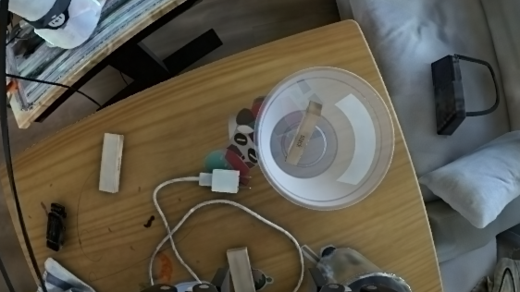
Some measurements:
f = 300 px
Q: Gripper-to-black toy vehicle at 56,215 alignment offset, please.
A: Left: 12 inches / up: 0 inches.
Q: What two moves in the plane perpendicular to the gripper's axis would put the TCP in line with the white charging cable at 203,176?
A: Left: 3 inches / up: 3 inches.
Q: does the gripper's pointing line pass within 1.6 inches of the point at 305,285
(Y/N)
A: N.
Q: Tell me how far the end effector's fingertips are from the rectangular block at 237,260.
A: Approximately 7 inches.
Q: In the approach direction, what's the distance between the fingertips and the black toy vehicle at 56,215?
A: Approximately 7 inches.
